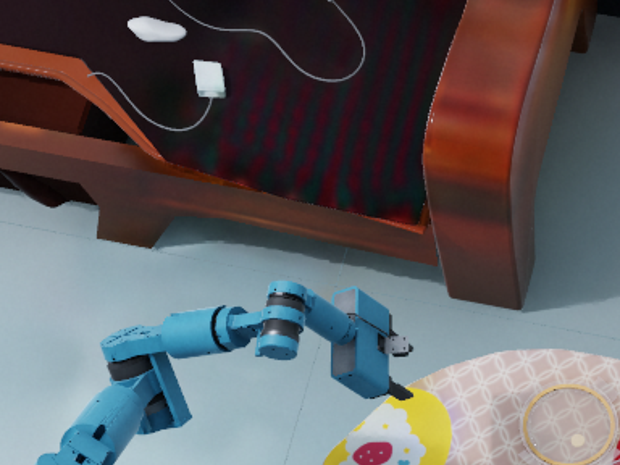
Is the round tub lid seen at (578, 438) less than 10 feet from the camera? Answer yes or no.
No
Would you say the spot at pixel (322, 291) sits under 10 feet away from the camera? Answer yes or no.
No
what depth is the spot at pixel (218, 138) at
[feet] Roughly is fine. Leave out the unit.
16
What's the camera's distance to the spot at pixel (65, 283) (feet)? Roughly is fine. Leave out the unit.
17
Looking at this photo, is the spot at pixel (457, 427) or the spot at pixel (128, 212) farther from where the picture was taken?
spot at pixel (128, 212)
How far back from the lens is the spot at pixel (304, 10) (feet)? Roughly is fine. Leave out the unit.
17
Would you say the spot at pixel (29, 78) lies more than 20 feet from where the camera is? Answer yes or no.
No
